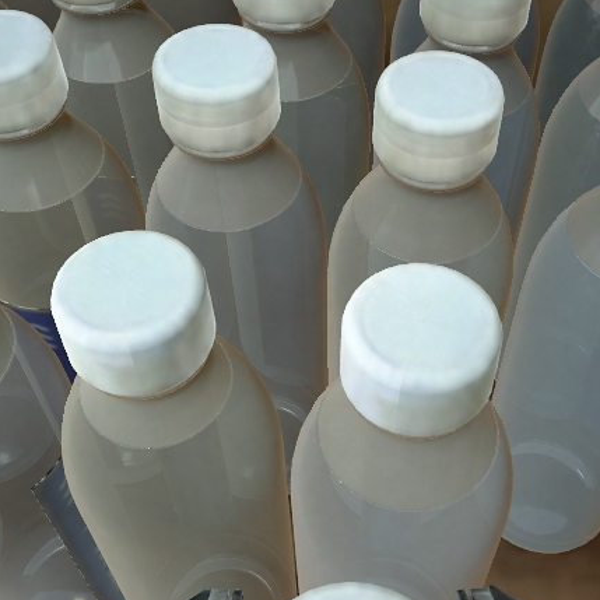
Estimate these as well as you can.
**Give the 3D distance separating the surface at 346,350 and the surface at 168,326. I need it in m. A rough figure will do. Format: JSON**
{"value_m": 0.04}

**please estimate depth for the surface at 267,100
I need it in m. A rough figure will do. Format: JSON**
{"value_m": 0.22}

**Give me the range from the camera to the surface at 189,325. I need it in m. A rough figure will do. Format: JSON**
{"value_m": 0.18}

